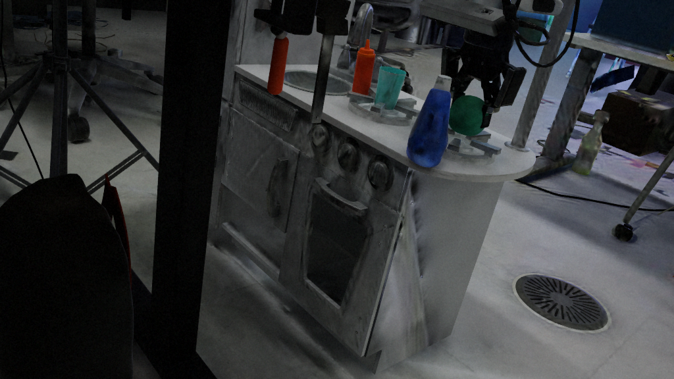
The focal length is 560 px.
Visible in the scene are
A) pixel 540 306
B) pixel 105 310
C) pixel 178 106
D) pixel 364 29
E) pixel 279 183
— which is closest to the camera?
pixel 105 310

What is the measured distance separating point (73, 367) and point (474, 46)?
680 mm

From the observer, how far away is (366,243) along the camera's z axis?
0.93 m

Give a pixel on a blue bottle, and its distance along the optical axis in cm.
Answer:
[436,115], 77.3 cm

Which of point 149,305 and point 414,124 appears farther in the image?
point 149,305

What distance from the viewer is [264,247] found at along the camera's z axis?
1.24 metres

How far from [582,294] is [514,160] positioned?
720 mm

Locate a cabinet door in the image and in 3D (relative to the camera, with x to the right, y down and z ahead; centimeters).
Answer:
(258, 163), at (-15.9, -5.3, 112.6)

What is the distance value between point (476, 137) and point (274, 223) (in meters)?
0.43

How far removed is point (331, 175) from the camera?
968 mm

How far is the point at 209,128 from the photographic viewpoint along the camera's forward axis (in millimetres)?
770

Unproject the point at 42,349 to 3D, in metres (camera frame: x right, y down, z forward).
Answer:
(-0.283, 0.153, 0.534)

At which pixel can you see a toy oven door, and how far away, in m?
(314, 268), 1.056 m

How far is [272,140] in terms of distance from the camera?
107.8 cm

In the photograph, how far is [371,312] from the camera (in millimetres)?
943

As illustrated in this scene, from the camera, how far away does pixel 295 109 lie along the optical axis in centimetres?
100.8

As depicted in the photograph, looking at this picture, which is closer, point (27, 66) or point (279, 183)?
point (279, 183)

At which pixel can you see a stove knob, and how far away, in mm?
(380, 175), 869 mm

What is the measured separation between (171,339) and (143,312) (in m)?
0.15

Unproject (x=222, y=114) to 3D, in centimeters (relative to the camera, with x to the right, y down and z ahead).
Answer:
(-24.6, -16.1, 120.1)

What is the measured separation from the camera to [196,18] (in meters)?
0.69
